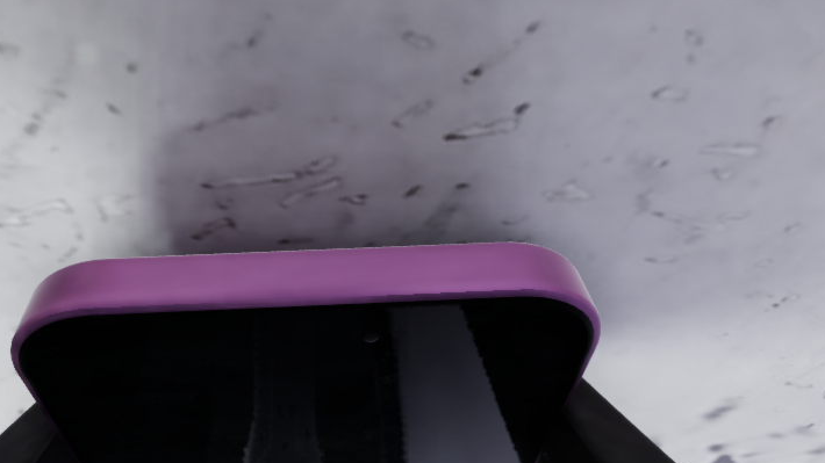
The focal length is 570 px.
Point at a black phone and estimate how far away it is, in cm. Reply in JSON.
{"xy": [214, 349], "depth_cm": 6.7}
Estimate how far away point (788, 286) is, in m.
0.101
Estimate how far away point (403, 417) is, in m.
0.080
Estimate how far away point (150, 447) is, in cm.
8.2
